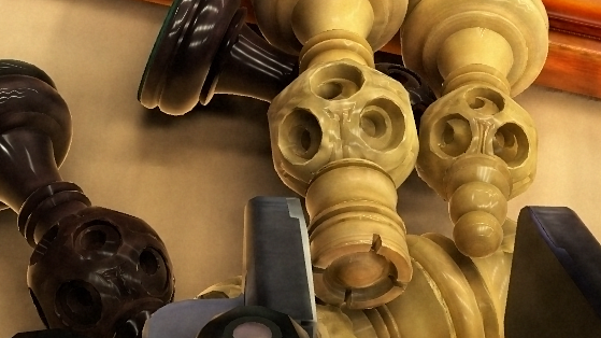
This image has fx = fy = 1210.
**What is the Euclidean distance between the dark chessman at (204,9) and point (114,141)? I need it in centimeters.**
3.3 centimeters.

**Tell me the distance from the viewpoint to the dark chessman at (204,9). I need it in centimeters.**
21.3 centimeters.

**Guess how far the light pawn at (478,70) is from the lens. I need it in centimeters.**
21.7 centimeters.

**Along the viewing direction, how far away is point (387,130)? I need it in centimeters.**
19.5 centimeters.

